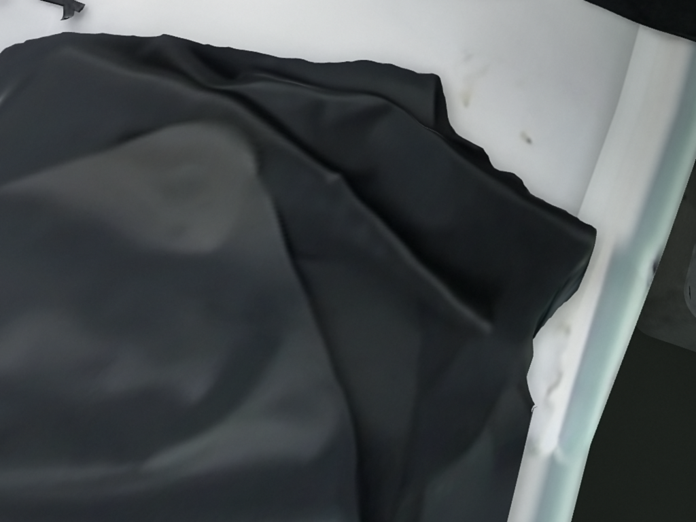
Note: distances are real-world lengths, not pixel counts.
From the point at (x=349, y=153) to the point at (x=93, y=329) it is 19.6 cm.
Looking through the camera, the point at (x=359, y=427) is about 38.5 cm away.
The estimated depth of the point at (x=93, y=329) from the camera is 39.8 cm.
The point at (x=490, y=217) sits 42.4 cm from the camera.
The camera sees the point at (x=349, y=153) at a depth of 42.8 cm.
